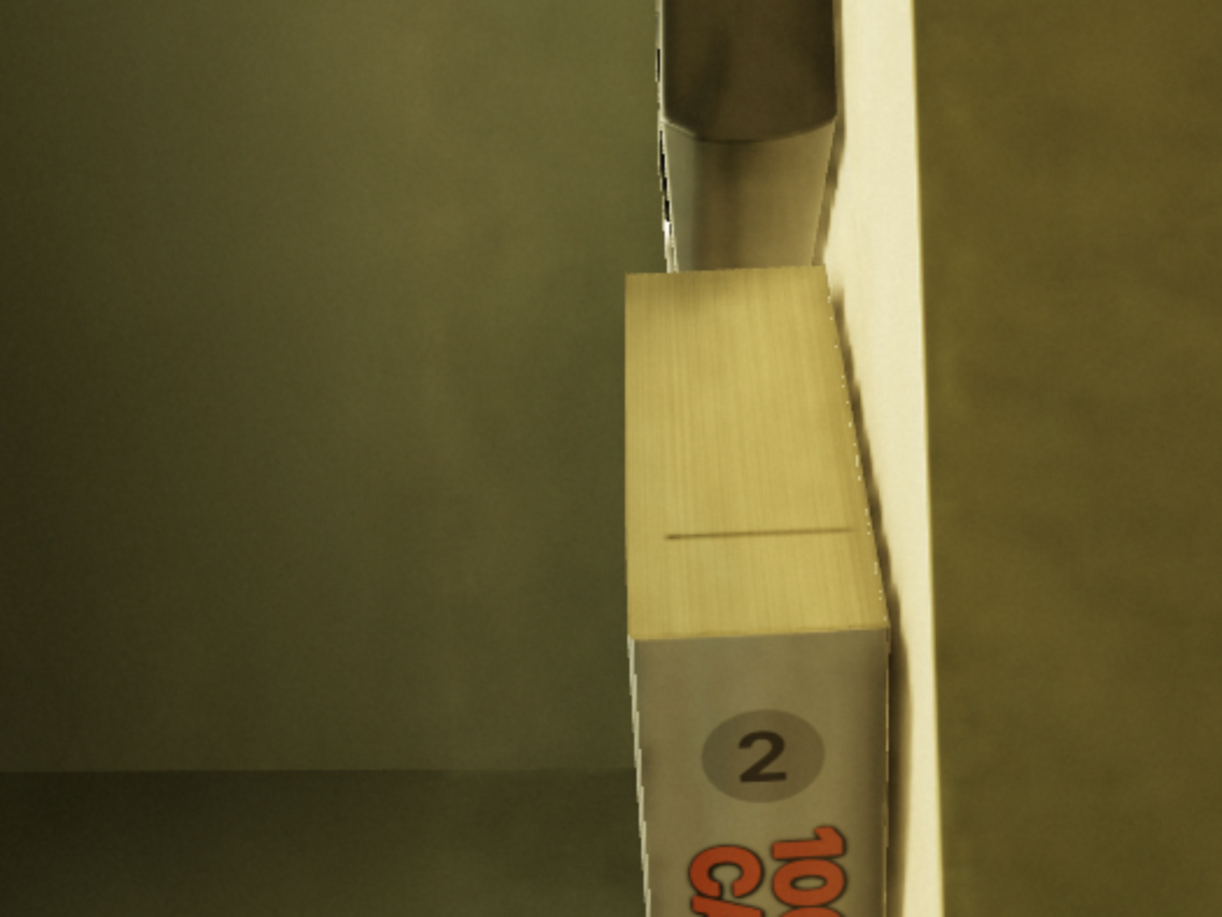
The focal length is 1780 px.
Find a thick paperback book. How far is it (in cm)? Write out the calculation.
Location: (759, 528)
Endpoints: (632, 687), (888, 681)
Apparent size = √((888 − 632)² + (687 − 681)²) = 256 px
Real size ≈ 2.8 cm
Distance from the camera = focal length × real size ÷ apparent size = 1780 × 2.8 ÷ 256 = 19.5 cm
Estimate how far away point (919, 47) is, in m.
0.174
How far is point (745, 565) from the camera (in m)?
0.206
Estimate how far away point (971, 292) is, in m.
0.172
